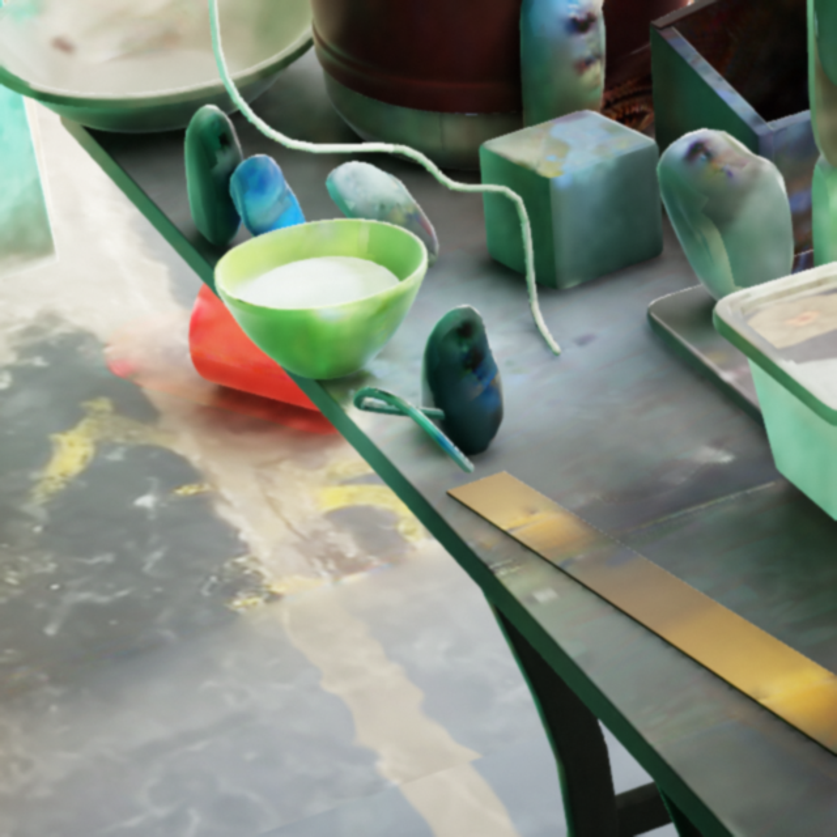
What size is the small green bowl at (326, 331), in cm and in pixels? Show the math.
True size ≈ 8.2 cm
Edge pixels: (236, 321), (424, 274)
Size in the image = √((424 − 236)² + (321 − 274)²) = 194 px
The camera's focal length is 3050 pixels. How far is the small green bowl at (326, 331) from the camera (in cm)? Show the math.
Distance from the camera = focal length × true size / size in the image = 3050 × 8.2 / 194 = 128.9 cm
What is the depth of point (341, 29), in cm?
145.8
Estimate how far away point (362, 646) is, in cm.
248.3
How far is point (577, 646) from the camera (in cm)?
114.0
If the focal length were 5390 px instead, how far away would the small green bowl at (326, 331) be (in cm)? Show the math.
Distance from the camera = focal length × true size / size in the image = 5390 × 8.2 / 194 = 227.8 cm
